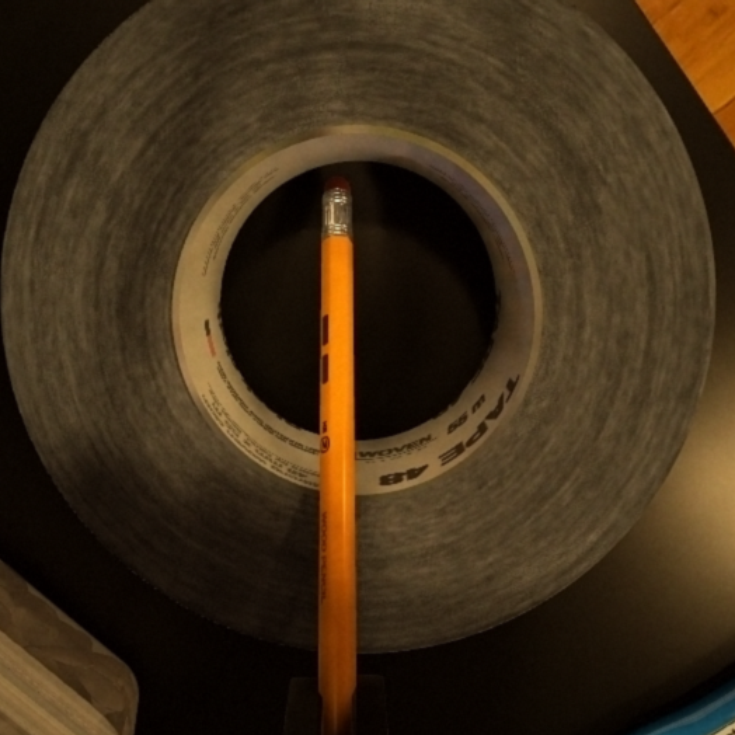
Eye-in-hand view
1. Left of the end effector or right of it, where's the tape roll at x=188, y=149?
Left
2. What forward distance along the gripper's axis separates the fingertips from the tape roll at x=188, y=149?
2.5 centimeters
